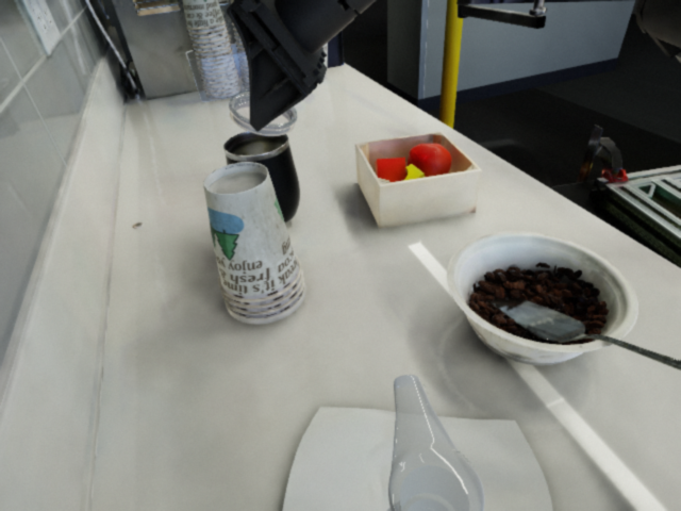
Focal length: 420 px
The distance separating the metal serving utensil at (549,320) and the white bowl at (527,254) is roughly 9 centimetres.
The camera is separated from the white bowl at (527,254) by 43 centimetres.
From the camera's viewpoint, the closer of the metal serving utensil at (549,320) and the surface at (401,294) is the metal serving utensil at (549,320).
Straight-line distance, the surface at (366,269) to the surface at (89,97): 61 centimetres.
